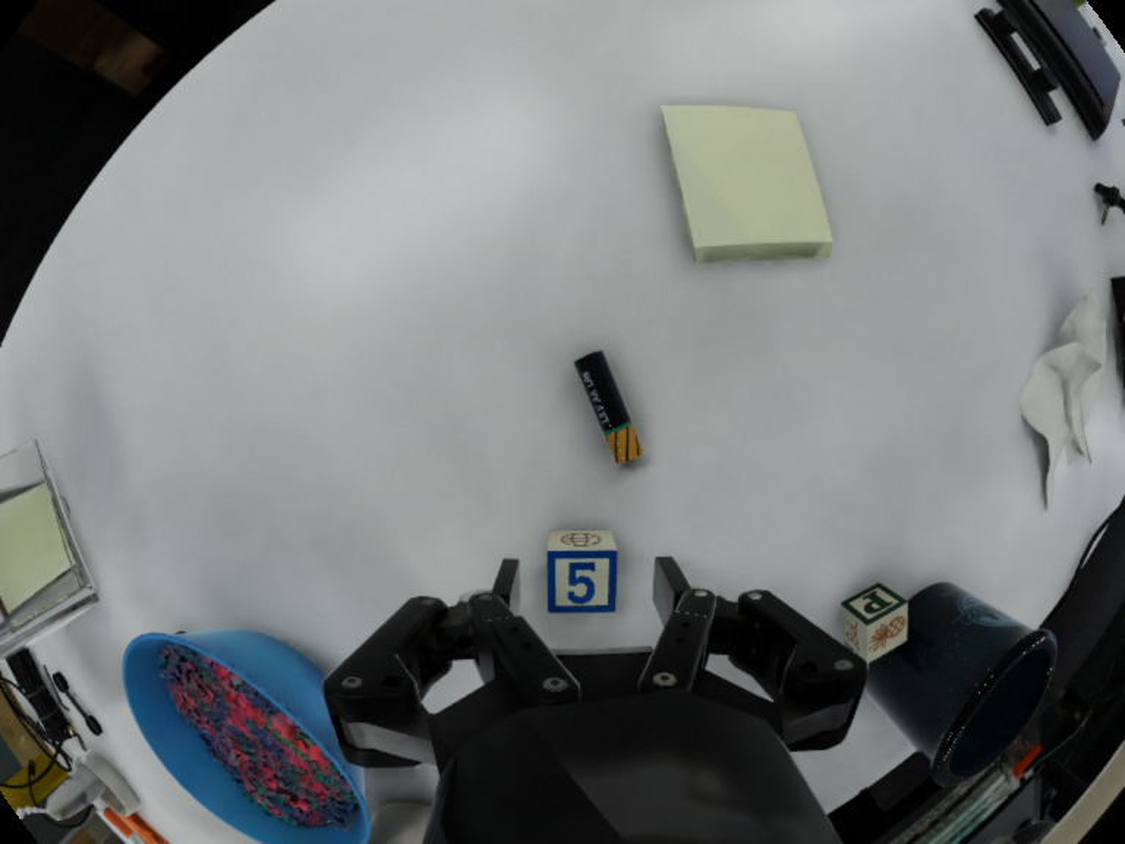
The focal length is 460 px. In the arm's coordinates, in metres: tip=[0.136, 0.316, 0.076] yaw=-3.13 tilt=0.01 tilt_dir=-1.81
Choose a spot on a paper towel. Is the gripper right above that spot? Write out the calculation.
Paper towel: pixel (1052, 418)
Spot straight below the gripper: (584, 559)
Error right in the picture ≈ 0.347 m
Error up in the picture ≈ 0.068 m
Picture right, in the arm's axes = (cos(yaw), sin(yaw)) = (cos(-3.13), sin(-3.13)) = (-1.000, -0.012)
Picture up, in the arm's axes = (-sin(yaw), cos(yaw)) = (0.012, -1.000)
Move = error right × picture right + error up × picture up = 0.347 × (-1.000, -0.012) + 0.068 × (0.012, -1.000) = (-0.346, -0.072) m
New position = tip + move = (0.136, 0.316) + (-0.346, -0.072) = (-0.210, 0.244) m
Distance to move = √((-0.346)² + (-0.072)²) = 0.353 m
Lined up (within 0.02 m)? 0.353 ≥ 0.02, so no
